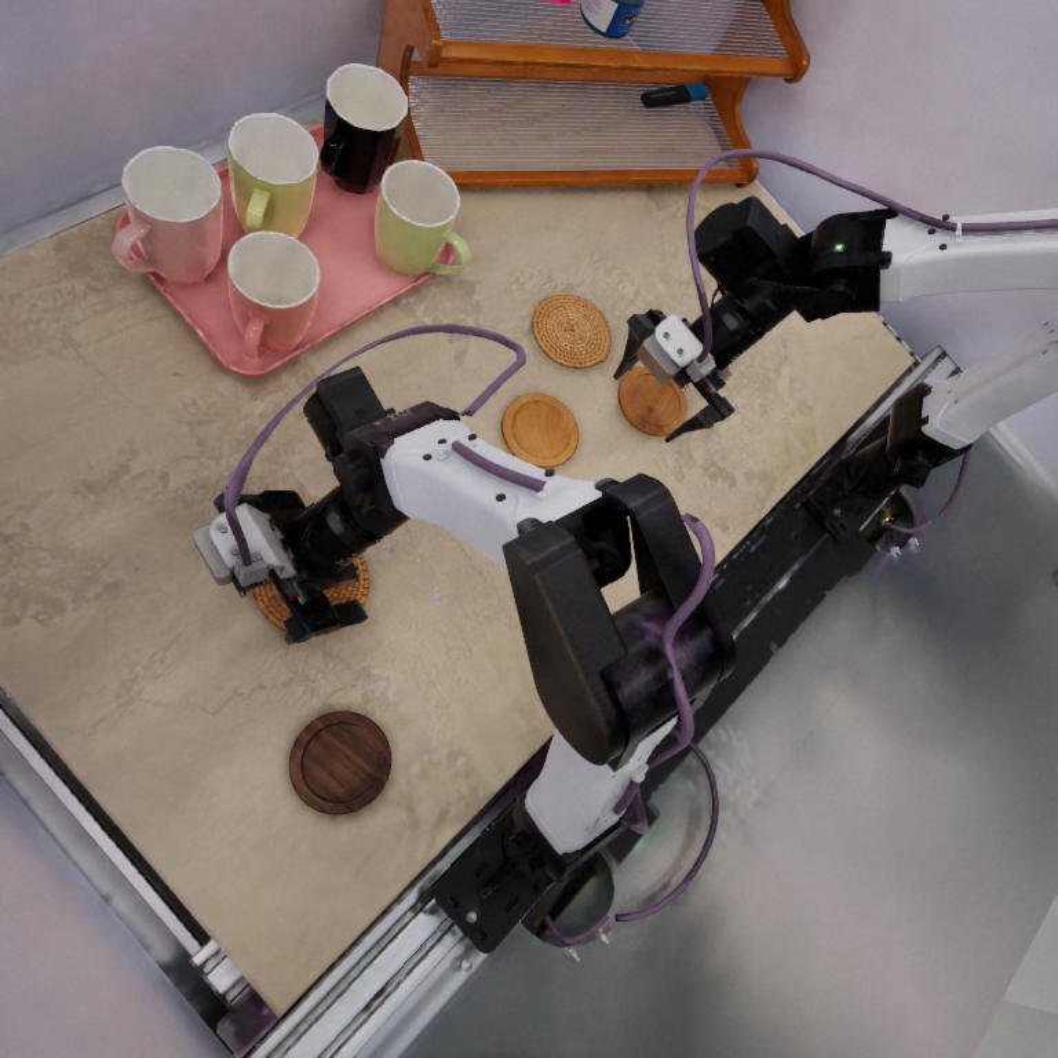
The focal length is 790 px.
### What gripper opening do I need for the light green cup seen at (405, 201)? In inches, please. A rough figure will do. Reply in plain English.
3 in

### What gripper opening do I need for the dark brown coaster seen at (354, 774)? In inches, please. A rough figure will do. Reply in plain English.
4 in

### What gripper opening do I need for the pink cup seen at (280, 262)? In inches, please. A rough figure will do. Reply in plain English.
3 in

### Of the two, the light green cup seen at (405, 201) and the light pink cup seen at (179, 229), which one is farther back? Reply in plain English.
The farther one is the light green cup.

